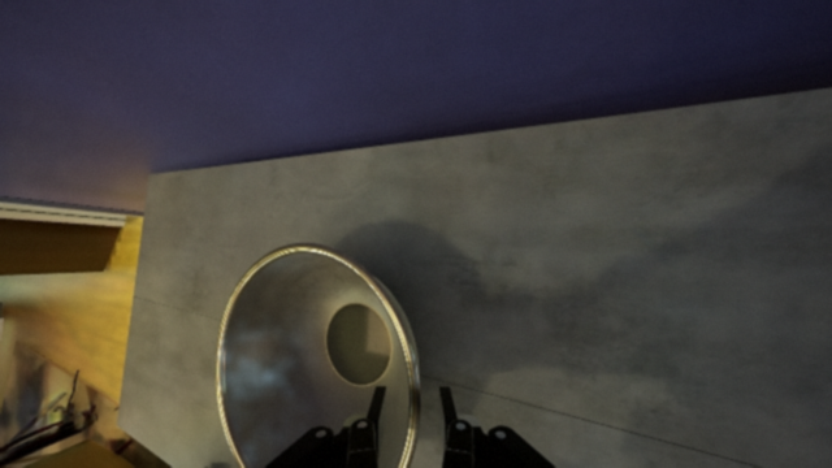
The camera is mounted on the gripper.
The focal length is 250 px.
Compared with the jaws, pixel x=273, y=131 is off to the left.
Between pixel x=311, y=294 and pixel x=417, y=102, the closer to the fingers is pixel x=311, y=294.
Projected onto the approach axis, the distance from the fingertips to pixel x=273, y=131 comes to 3.4 inches.
